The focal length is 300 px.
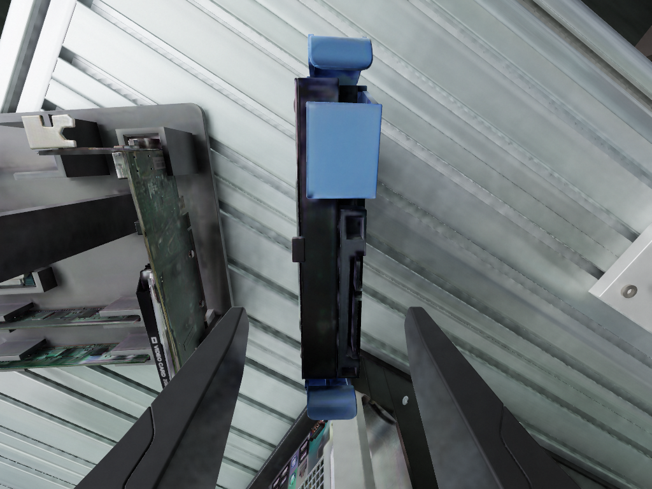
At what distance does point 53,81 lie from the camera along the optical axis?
219 mm

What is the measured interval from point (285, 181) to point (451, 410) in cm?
20.2

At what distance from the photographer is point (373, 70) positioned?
21.9 cm

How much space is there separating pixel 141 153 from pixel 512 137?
25.6 cm

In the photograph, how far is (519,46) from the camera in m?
0.215

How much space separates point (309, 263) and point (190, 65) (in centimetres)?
21.5

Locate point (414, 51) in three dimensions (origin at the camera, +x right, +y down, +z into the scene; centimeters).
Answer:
(6.4, -13.8, 21.6)

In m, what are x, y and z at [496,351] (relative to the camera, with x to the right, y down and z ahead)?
(0.161, 0.102, 0.285)

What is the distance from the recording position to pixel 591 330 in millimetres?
280

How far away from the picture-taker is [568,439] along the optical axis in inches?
12.39

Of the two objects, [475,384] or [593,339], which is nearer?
[475,384]

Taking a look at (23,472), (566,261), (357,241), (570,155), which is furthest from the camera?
(23,472)

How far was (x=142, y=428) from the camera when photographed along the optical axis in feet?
0.203

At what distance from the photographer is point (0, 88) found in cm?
22.0

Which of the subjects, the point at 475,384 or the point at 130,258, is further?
the point at 130,258

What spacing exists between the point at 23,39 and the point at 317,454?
38.3 centimetres

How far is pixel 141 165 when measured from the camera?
0.530 feet
